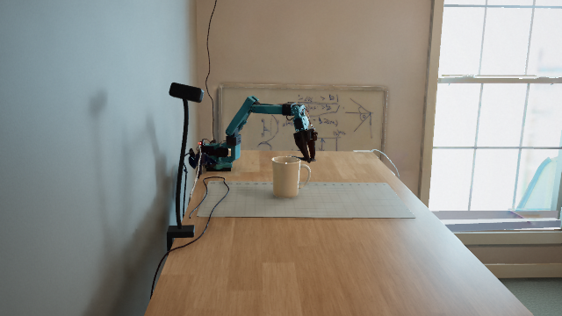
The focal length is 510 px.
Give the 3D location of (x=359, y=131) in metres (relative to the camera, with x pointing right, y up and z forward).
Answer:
(0.408, 0.139, 2.634)

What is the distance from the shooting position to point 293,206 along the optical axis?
51.06 inches

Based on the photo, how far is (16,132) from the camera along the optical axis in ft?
1.980

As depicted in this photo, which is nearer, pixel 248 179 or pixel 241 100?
pixel 248 179

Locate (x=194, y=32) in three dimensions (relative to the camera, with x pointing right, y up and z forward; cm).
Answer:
(-40.8, 59.0, 239.3)

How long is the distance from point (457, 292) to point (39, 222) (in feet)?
2.218

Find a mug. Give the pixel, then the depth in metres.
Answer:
[282, 174], 1.341 metres

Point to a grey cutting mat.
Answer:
(381, 207)

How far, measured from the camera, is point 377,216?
48.83 inches

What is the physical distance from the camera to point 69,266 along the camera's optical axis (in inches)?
30.69

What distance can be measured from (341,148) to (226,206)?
4.738ft

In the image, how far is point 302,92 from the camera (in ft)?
8.470

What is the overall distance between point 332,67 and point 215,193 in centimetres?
137.7

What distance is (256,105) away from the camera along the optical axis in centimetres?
154.7

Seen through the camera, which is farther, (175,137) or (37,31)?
(175,137)

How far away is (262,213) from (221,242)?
194 mm

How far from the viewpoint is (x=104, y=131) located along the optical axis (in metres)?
0.956

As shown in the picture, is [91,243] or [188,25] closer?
[91,243]

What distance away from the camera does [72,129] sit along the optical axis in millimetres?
790
